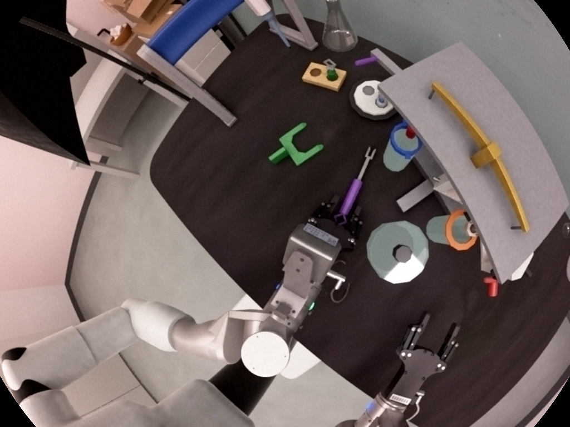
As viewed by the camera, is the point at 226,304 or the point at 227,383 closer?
the point at 227,383

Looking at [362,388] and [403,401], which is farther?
[362,388]

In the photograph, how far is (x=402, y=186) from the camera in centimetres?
37.6

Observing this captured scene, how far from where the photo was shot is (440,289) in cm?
34.0

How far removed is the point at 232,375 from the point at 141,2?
1.652 metres

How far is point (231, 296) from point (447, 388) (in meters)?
1.209

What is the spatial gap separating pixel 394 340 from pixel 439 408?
26.5 centimetres

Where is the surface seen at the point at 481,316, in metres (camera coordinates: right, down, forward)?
(0.401, 0.210, 0.302)

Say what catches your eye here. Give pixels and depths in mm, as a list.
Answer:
- fork [348, 200]: 389 mm
- grey stand [494, 183]: 146 mm
- pale teal rounded vessel [401, 254]: 277 mm
- clear conical flask [345, 35]: 374 mm

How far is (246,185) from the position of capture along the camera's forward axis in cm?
46.7

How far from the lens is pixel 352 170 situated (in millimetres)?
406

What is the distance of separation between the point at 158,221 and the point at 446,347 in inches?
68.70

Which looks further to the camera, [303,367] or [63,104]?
[303,367]

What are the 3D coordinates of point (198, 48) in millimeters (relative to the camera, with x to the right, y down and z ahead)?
(-524, -1003, 1044)

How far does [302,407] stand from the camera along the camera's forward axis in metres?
1.107

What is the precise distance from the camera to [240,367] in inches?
17.92

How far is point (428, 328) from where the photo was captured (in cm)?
33.9

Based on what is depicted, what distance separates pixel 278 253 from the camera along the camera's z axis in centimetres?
43.8
